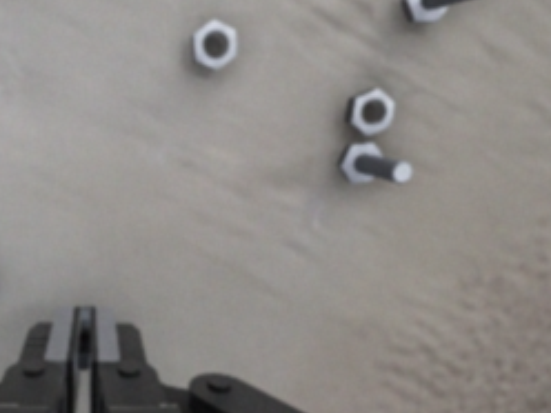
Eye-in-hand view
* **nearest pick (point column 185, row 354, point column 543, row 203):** point column 185, row 354
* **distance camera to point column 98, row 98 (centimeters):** 16
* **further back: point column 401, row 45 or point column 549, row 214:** point column 549, row 214
